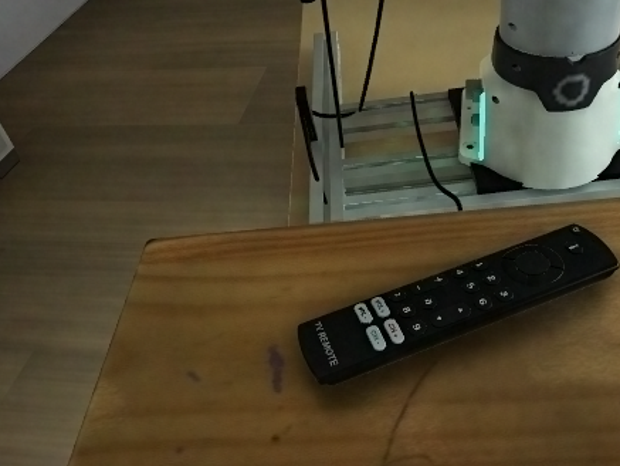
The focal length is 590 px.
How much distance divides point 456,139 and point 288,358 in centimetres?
53.1

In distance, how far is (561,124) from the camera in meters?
0.547

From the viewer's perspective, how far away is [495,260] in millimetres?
287

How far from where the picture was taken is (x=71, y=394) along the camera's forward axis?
146.4 cm

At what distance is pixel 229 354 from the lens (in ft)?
0.956

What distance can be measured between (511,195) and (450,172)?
8.2 centimetres

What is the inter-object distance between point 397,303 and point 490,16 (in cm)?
85.7

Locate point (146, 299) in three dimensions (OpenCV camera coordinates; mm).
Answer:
(-88, 36, 328)

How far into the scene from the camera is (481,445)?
236 millimetres

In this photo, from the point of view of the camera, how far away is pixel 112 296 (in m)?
1.685

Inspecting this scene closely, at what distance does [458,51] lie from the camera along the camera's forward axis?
910mm

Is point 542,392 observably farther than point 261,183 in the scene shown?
No

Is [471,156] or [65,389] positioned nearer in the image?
[471,156]

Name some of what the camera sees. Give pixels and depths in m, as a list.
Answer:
- black remote control [368,338]: 0.265 m

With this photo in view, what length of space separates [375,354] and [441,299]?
43mm

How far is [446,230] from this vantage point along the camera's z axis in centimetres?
32.8

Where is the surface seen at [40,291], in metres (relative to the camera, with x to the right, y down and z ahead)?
(-0.760, 0.166, 1.743)

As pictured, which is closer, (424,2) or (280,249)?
(280,249)
